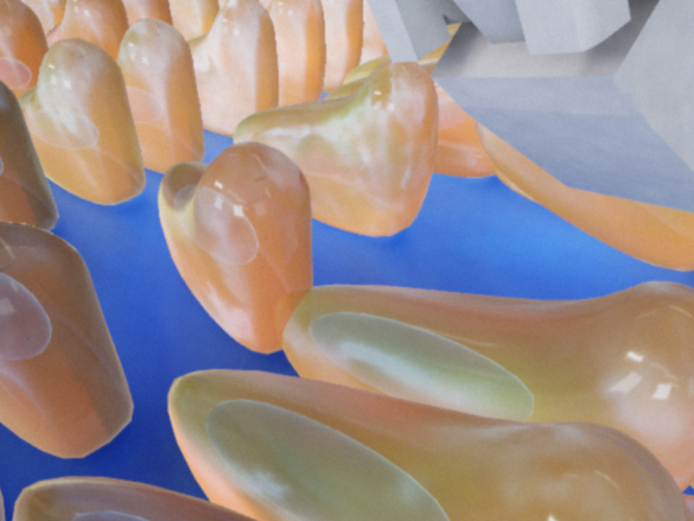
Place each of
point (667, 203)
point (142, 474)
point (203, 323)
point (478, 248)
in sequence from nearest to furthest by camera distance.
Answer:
point (667, 203)
point (142, 474)
point (203, 323)
point (478, 248)

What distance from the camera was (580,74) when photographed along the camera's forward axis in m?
0.059

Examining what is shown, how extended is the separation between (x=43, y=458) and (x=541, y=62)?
0.125 m

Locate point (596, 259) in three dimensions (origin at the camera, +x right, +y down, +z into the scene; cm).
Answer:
(7.9, 0.0, 15.9)

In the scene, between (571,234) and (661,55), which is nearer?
(661,55)

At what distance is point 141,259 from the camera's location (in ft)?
0.554

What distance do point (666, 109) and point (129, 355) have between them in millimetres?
130

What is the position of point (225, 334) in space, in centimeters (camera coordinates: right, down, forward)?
(-3.3, 2.0, 14.2)

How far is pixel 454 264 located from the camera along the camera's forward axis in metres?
0.160

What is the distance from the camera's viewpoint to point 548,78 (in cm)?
6.3

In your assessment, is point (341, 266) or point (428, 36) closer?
point (428, 36)

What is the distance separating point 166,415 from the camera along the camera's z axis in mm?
123

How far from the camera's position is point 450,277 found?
15.6 centimetres

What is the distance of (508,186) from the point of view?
19.3 centimetres

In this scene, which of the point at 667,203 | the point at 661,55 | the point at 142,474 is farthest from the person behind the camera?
the point at 142,474

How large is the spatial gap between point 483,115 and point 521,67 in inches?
0.73

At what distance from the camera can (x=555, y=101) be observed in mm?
67

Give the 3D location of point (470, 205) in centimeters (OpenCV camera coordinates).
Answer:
(4.5, -2.0, 18.5)

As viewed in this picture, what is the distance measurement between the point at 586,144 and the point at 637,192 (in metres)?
0.020

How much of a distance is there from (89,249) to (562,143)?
0.499 ft

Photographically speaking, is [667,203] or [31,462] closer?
[667,203]

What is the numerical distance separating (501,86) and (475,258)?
0.095 m

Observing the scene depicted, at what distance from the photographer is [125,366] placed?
0.443ft
